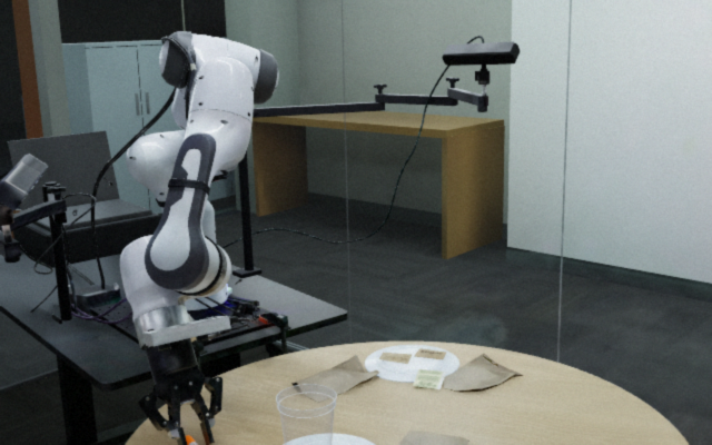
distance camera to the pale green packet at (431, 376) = 1.59 metres
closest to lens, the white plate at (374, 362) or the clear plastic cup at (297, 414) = The clear plastic cup
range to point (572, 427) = 1.39 metres
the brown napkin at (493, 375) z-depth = 1.60 metres
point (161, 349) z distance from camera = 1.29 metres
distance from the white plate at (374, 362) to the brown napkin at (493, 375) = 0.24 metres
